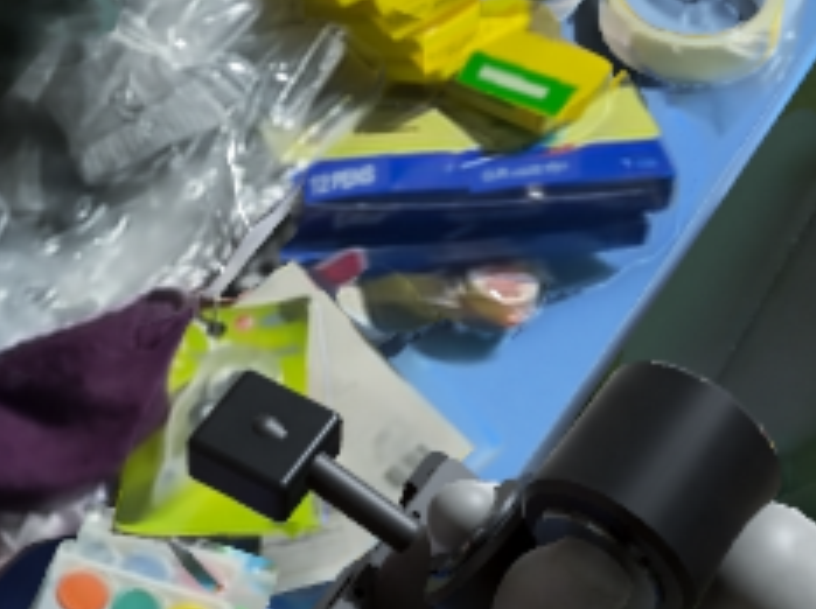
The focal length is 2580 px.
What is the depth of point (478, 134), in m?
1.368
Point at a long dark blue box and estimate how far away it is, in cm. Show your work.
Position in the image: (569, 239)
Edge pixels: (474, 147), (484, 279)
Apparent span = sqrt((484 - 474)^2 + (279 - 147)^2) = 132 px
Physical span: about 7.0 cm
Distance from the camera = focal length * physical span / apparent span = 2580 * 7.0 / 132 = 136.8 cm
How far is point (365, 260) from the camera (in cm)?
131.8
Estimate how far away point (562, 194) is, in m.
1.350
